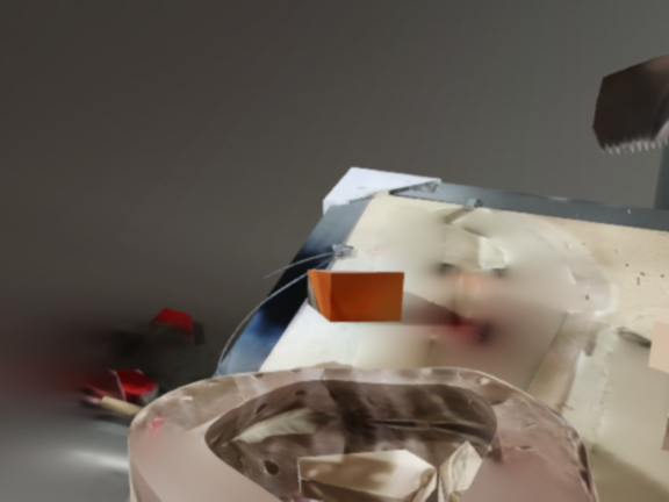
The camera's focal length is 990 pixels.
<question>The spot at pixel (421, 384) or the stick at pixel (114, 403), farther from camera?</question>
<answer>The stick at pixel (114, 403).</answer>
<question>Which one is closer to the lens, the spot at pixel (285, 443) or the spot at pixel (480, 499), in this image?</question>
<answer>The spot at pixel (480, 499).</answer>
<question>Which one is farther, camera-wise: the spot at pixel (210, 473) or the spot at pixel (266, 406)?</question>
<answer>The spot at pixel (266, 406).</answer>
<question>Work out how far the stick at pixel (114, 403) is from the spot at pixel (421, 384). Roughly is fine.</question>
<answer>Approx. 101 cm.</answer>
